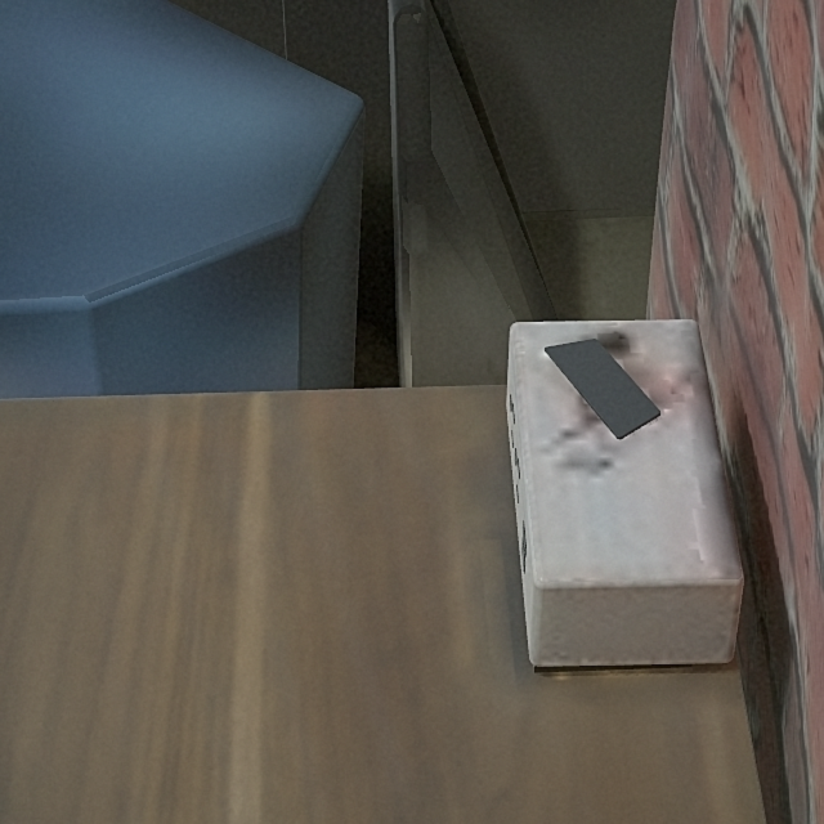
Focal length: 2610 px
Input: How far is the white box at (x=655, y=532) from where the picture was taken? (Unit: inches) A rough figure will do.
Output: about 35in
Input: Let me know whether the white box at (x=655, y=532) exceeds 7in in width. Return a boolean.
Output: false
